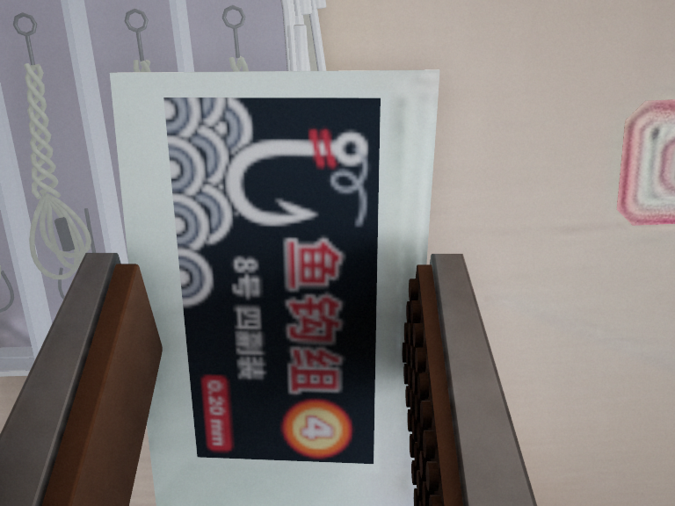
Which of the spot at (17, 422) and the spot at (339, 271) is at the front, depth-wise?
spot at (17, 422)
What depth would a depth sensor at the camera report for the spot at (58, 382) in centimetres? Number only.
8.3
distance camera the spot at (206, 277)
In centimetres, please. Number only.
10.7
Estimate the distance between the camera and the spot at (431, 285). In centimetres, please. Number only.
9.5
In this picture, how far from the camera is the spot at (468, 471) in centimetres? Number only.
7.5
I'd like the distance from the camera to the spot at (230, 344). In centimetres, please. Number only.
11.1
